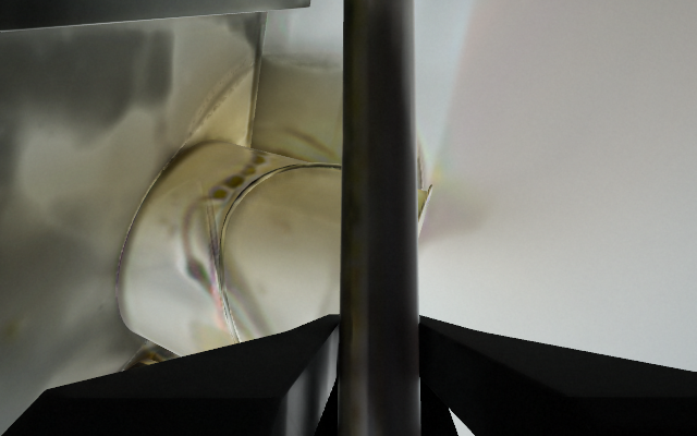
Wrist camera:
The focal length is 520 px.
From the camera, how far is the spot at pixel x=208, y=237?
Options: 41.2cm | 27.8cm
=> 41.2cm
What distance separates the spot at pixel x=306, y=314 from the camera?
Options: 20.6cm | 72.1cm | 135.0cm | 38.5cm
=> 38.5cm
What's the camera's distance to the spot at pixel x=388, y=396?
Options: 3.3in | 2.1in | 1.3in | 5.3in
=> 3.3in
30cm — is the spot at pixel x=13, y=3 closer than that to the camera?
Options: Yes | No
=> Yes
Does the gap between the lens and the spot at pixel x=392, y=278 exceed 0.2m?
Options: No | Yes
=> No
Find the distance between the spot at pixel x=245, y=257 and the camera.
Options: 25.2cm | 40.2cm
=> 40.2cm
